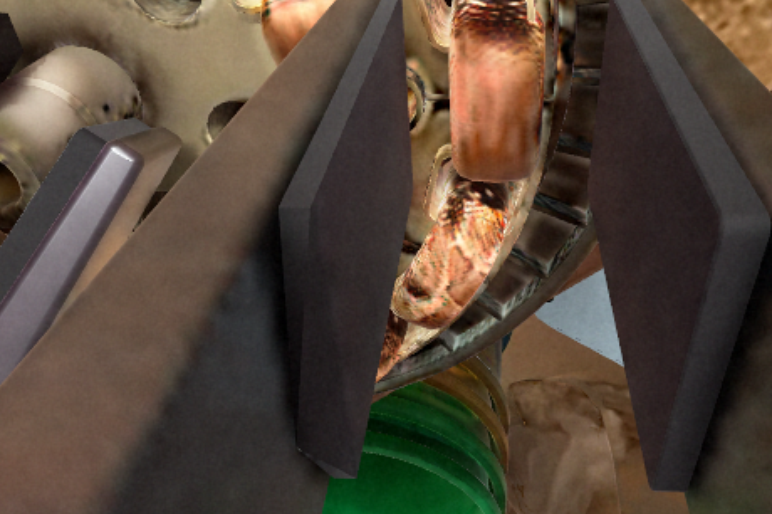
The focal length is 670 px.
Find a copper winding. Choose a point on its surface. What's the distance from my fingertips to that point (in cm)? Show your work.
Where the fingertips would meet: pixel (505, 98), depth ≈ 9.1 cm
Copper winding: pixel (484, 52), depth ≈ 8.9 cm
Forward = object depth - fingertip depth = 8.9 - 9.1 = -0.2 cm
Right of the fingertips ≈ -0.3 cm
Down from the fingertips ≈ -0.6 cm
Total distance = √(forward² + right² + down²) = √((-0.2)² + (-0.3)² + (-0.6)²) = 0.7 cm
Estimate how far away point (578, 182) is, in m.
0.133
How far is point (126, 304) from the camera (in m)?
0.033
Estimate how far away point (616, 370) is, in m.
1.242
